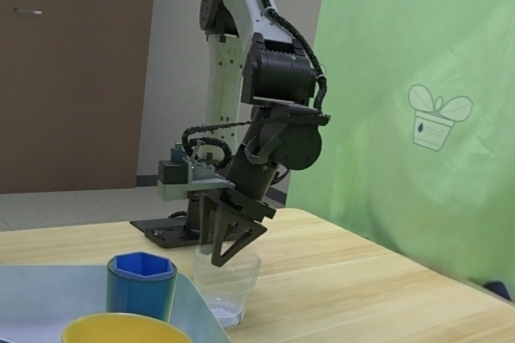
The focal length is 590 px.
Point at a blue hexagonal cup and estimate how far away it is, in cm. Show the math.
Pixel: (152, 268)
Edge pixels: (113, 265), (171, 265)
Size in the image = 171 − 113 = 58 px
Real size ≈ 6.1 cm
Distance from the camera = focal length × real size ÷ size in the image = 590 × 6.1 ÷ 58 = 62.1 cm
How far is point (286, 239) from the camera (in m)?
1.116
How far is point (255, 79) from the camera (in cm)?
71.1
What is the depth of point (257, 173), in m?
0.735
